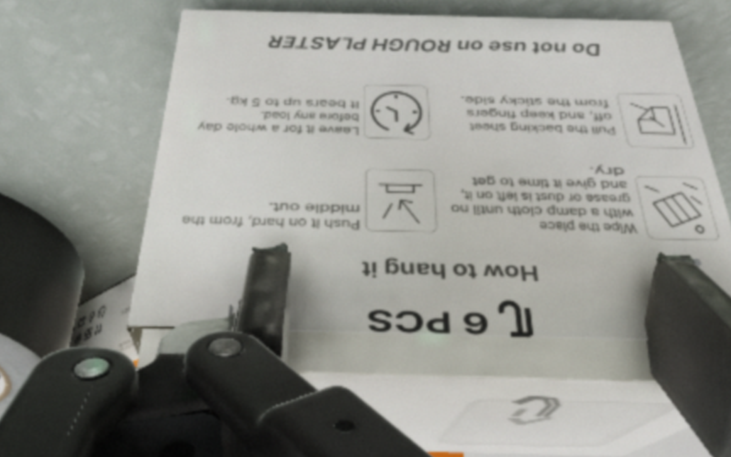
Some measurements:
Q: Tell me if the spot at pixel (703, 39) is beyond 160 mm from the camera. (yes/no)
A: yes
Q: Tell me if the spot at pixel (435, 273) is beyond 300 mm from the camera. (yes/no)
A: no
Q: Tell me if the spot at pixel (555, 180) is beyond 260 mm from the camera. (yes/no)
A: no
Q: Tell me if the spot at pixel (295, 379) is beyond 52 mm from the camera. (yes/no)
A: yes
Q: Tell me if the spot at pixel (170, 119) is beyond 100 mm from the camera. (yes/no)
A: yes
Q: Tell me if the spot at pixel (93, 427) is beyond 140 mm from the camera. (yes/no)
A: no
